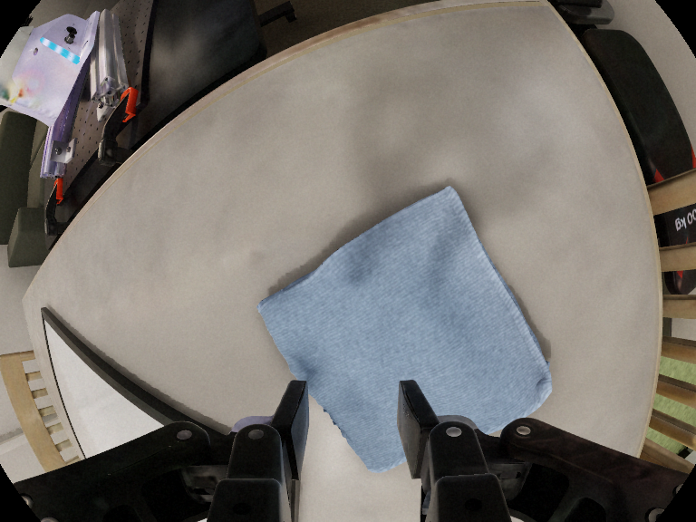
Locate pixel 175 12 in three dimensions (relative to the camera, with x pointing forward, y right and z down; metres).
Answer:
(0.230, -0.251, -0.362)

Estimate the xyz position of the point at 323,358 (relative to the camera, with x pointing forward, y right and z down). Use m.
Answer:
(0.168, -0.015, 0.062)

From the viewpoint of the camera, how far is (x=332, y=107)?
0.166m

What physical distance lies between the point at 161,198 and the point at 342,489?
30.1cm

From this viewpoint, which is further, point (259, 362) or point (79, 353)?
point (79, 353)

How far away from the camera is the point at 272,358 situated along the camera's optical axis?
18.7 cm

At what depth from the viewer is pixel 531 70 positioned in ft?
0.435

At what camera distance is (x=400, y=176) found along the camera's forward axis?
0.160 metres

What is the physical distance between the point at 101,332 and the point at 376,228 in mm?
359

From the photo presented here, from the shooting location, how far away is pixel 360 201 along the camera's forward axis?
0.545 ft

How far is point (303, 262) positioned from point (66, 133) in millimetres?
519

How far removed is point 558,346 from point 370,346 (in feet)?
0.424

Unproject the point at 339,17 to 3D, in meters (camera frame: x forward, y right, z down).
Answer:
(0.887, -0.038, -1.066)

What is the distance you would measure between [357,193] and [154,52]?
0.374 metres

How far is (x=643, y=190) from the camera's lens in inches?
4.61

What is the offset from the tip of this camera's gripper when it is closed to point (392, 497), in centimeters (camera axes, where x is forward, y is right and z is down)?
(7.1, 3.6, 14.6)

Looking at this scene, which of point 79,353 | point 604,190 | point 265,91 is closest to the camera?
point 604,190

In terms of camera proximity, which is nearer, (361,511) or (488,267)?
(488,267)

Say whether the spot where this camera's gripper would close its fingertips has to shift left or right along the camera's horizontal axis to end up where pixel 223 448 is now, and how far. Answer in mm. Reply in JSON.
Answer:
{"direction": "left", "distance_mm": 35}

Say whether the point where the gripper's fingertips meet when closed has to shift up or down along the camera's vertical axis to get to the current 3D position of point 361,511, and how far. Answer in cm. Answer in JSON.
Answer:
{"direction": "down", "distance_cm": 17.4}

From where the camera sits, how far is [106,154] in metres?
0.211

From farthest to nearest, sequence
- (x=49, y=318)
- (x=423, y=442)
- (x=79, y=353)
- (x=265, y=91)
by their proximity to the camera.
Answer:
(x=49, y=318), (x=79, y=353), (x=265, y=91), (x=423, y=442)

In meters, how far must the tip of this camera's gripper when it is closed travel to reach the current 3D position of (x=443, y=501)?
0.076

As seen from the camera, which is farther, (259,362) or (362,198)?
(259,362)

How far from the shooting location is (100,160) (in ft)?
0.683

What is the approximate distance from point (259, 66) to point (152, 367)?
29.9cm

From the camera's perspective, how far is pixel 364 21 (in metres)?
0.156
